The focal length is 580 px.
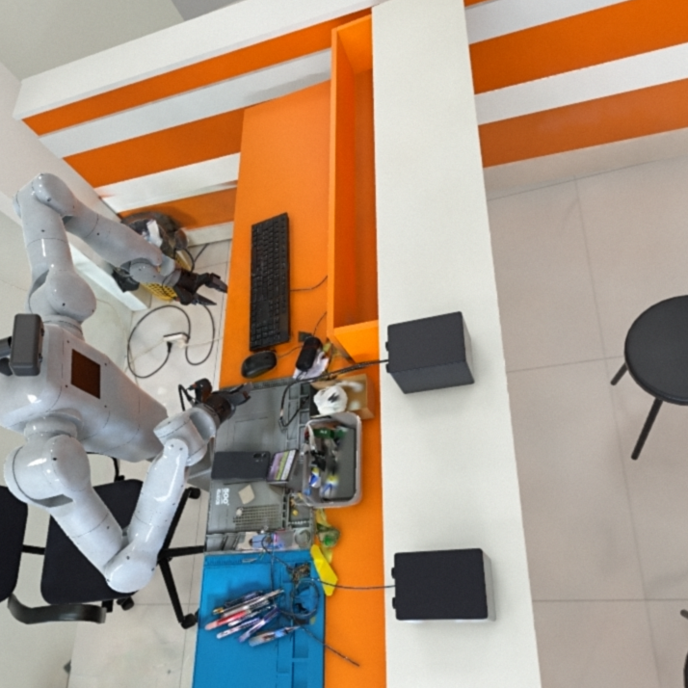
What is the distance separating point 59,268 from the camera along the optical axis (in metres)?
1.32

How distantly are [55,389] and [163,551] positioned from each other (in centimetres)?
123.9

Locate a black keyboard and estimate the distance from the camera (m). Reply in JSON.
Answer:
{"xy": [268, 315], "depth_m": 1.638}

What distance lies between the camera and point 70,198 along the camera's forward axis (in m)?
1.45

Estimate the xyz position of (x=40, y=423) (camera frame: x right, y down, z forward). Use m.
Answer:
(-0.596, 0.158, 1.123)

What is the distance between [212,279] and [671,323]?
4.196 ft

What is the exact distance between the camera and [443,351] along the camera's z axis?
109.5 cm

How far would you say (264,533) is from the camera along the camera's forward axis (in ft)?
4.42

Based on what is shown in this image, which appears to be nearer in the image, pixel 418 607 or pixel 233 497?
pixel 418 607

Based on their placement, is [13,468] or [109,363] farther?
[109,363]

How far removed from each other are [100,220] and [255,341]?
49.9cm

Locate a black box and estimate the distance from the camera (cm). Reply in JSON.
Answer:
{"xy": [446, 340], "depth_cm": 110.4}

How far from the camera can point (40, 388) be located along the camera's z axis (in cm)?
112.0

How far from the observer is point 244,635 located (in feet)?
4.06

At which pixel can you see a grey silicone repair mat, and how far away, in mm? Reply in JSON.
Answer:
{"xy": [220, 524], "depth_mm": 1406}

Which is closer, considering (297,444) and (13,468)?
(13,468)

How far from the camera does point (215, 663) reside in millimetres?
1243

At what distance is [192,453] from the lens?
3.904 ft

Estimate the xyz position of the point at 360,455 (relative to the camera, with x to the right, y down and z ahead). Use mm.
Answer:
(38, 254, 1291)

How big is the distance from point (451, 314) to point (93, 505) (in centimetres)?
81.6
